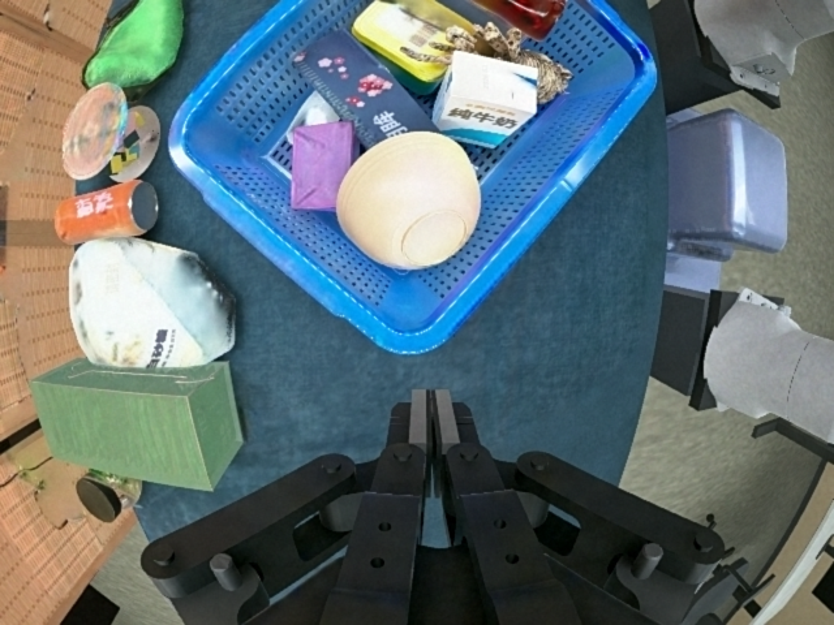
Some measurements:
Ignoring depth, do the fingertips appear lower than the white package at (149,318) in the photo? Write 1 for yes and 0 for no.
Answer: 1
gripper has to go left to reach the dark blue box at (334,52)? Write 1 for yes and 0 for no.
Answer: 1
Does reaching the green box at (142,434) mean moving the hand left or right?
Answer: left
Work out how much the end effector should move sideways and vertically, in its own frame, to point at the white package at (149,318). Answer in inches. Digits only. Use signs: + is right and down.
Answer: -10.6, 0.4
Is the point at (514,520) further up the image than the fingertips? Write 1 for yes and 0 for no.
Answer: 0
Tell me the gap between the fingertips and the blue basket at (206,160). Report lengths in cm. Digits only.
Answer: 23.9
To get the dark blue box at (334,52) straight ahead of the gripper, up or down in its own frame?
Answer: up
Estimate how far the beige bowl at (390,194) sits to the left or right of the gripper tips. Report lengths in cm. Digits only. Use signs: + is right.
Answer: -2.2
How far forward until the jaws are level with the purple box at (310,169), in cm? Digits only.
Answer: 16.0
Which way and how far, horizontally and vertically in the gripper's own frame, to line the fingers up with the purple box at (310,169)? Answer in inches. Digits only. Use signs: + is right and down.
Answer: -3.4, -4.3
